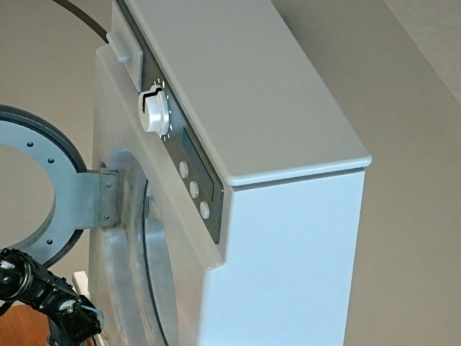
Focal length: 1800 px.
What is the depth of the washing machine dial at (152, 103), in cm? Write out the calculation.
True size ≈ 4.5 cm
Opposite edges: (151, 87), (155, 131)
Size in pixels = √((155 − 151)² + (131 − 87)²) = 44 px
Distance from the camera = focal length × true size / size in pixels = 1800 × 4.5 / 44 = 184.1 cm
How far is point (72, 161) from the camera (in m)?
1.966
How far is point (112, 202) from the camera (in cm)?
200.0
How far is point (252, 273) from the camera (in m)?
1.679
